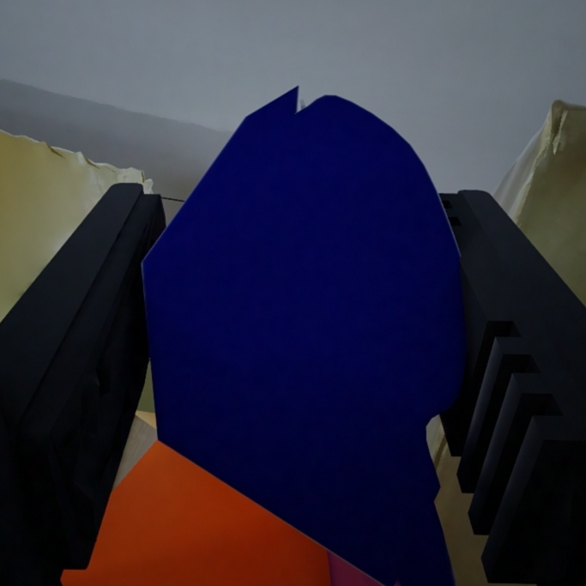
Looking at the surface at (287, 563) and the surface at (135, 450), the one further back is the surface at (135, 450).
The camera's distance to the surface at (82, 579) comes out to 105 mm.
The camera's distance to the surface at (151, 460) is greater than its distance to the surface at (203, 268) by 61 mm.
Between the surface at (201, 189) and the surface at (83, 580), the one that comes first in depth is the surface at (201, 189).
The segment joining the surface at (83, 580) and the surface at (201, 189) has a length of 85 mm.
